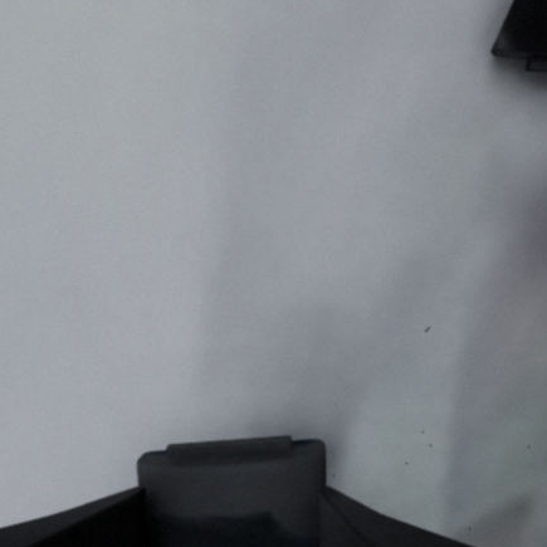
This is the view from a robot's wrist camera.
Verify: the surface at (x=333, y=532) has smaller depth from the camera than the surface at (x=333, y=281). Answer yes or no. yes
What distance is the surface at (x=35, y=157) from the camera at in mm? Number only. 122
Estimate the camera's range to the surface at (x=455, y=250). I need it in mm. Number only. 125
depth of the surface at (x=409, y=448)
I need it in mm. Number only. 135
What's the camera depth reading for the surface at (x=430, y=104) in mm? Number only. 120
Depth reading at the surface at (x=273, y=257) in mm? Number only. 126
